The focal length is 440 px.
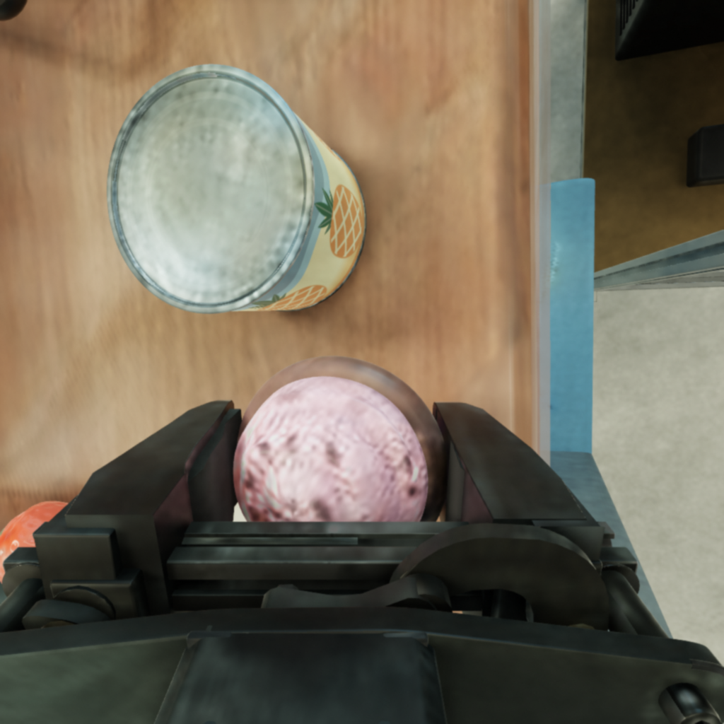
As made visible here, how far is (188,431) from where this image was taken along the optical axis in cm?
9.1

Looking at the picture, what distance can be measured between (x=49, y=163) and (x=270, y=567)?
0.218 meters

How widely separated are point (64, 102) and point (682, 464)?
2.949 ft

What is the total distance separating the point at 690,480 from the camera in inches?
28.58

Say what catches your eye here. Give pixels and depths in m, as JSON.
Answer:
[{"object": "yellow pineapple can", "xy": [211, 218], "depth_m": 0.121}]

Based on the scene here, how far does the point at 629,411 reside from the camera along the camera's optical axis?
2.425 ft

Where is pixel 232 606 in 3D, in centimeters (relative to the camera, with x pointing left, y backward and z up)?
(2.1, -7.0, -3.9)

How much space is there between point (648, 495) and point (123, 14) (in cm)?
89.7

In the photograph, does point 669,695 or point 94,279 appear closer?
point 669,695

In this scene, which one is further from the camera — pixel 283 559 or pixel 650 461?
pixel 650 461

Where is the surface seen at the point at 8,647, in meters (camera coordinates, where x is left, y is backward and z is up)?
(0.041, -0.051, -0.033)

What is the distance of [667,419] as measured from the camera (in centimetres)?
72.5

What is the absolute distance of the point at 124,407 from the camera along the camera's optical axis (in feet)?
0.662

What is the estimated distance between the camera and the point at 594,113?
0.560 meters

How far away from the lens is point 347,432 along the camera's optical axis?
0.271 feet

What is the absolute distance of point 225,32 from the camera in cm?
16.7

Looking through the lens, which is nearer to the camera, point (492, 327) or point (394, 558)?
point (394, 558)

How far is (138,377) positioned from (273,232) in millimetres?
120
